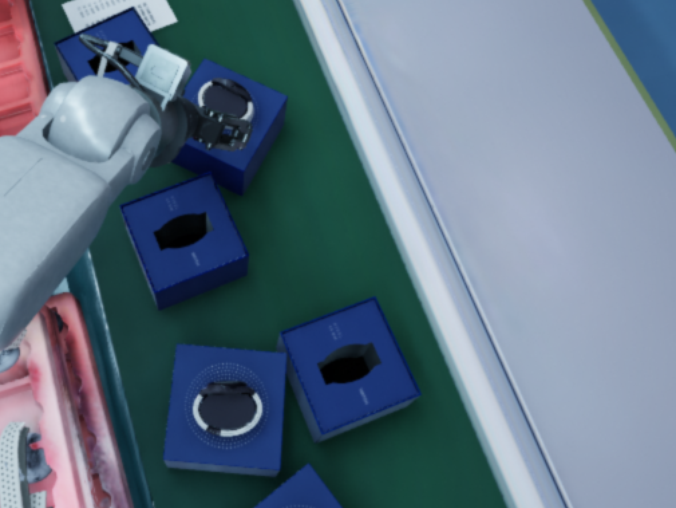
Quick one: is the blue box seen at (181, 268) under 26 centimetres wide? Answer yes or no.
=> yes
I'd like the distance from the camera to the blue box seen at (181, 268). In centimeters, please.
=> 94.2 centimetres
